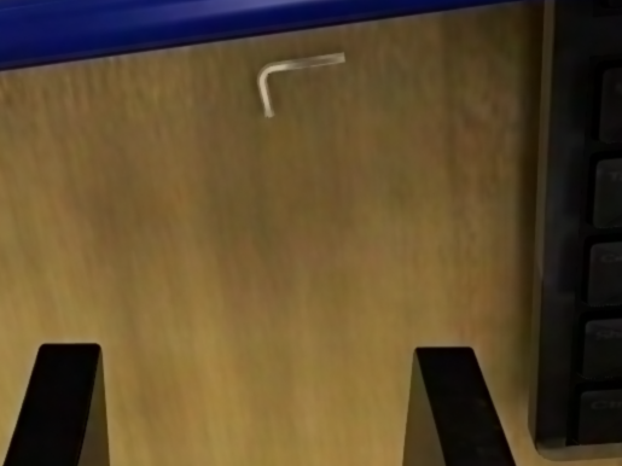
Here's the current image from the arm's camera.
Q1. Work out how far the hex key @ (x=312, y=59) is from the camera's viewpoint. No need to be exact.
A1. 23 cm

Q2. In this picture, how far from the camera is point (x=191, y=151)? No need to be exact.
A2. 24 cm

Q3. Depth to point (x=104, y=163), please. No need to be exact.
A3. 24 cm

